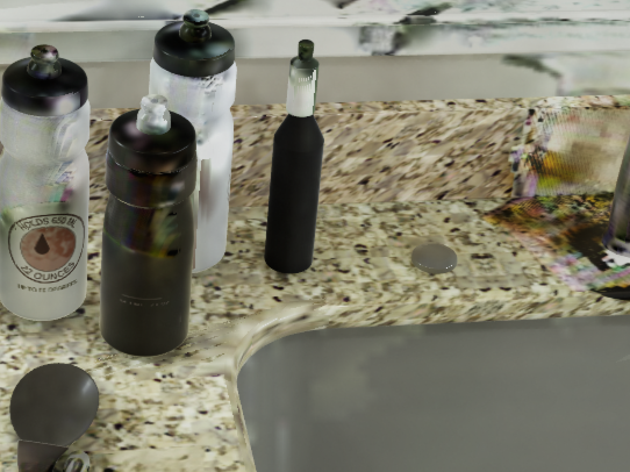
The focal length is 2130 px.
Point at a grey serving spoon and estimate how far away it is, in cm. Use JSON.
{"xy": [52, 395], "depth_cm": 165.4}
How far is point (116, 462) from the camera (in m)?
1.61
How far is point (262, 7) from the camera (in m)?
1.82
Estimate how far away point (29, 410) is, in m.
1.64
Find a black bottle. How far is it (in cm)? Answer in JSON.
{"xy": [293, 251], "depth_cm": 181.7}
